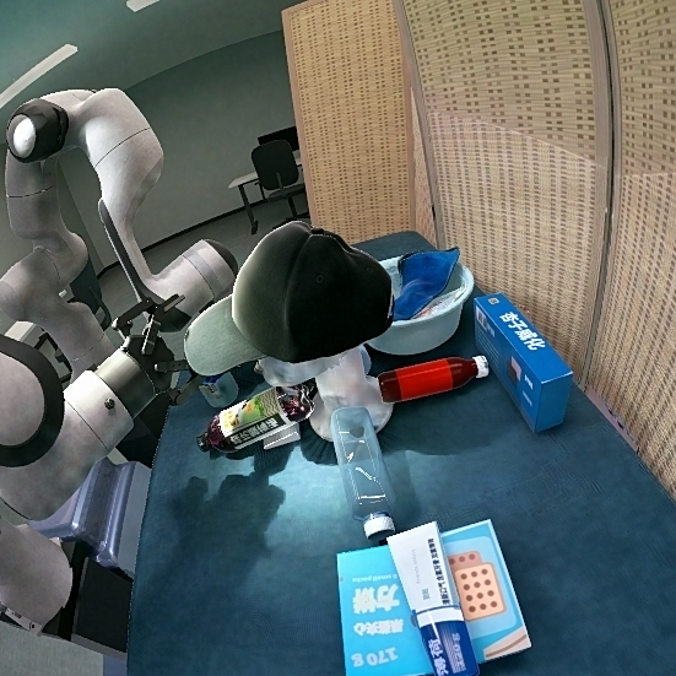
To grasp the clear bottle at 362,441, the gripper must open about 5.4 cm.
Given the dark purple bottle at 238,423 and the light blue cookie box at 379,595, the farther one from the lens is the dark purple bottle.
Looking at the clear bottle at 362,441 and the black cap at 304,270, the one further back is the clear bottle.
